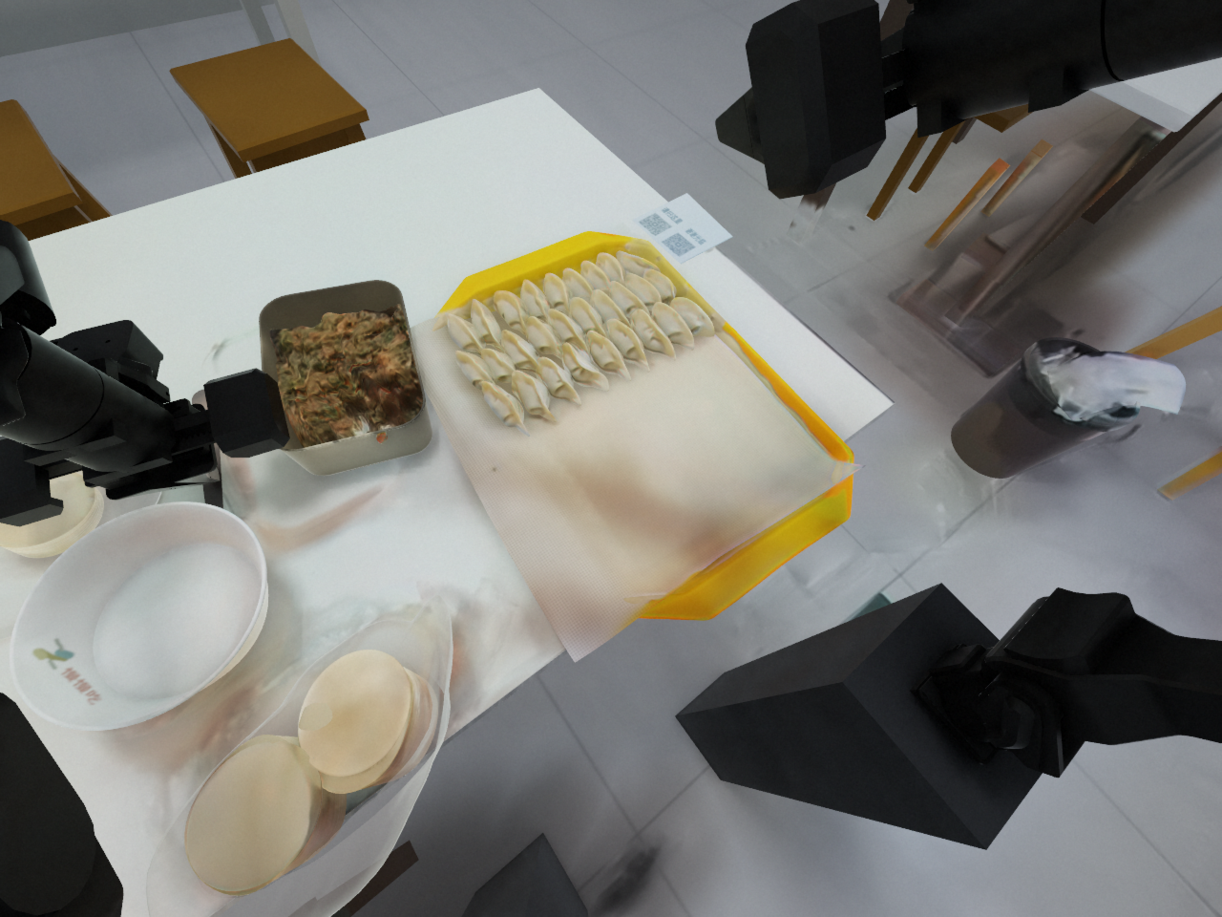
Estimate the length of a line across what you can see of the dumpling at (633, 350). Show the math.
Real span ≈ 6.9 cm
Endpoints: (609, 319), (649, 371)
Apparent span = √((649 - 609)² + (371 - 319)²) = 66 px
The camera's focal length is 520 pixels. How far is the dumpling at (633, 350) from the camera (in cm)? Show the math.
Depth = focal length × real span / apparent span = 520 × 6.9 / 66 = 54.4 cm
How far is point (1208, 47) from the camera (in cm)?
15.7
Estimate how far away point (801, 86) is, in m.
0.185
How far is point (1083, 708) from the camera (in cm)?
29.1
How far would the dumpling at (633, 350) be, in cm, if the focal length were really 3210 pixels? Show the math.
Depth = focal length × real span / apparent span = 3210 × 6.9 / 66 = 335.6 cm
